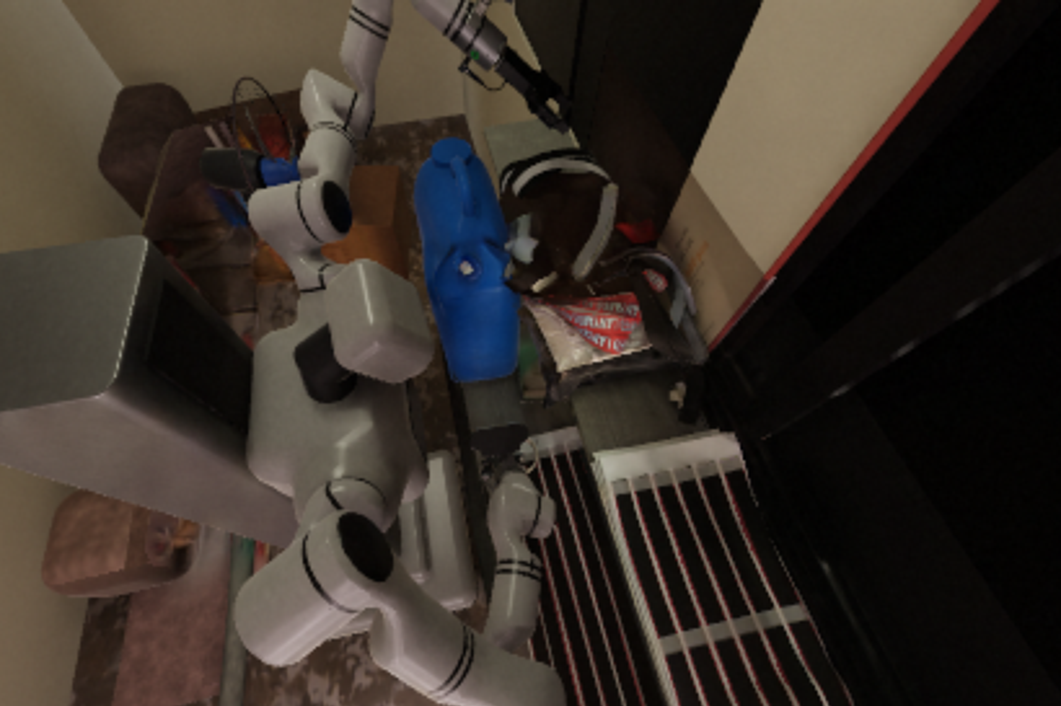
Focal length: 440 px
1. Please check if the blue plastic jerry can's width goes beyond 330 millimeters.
no
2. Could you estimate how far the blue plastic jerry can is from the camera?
708 millimeters
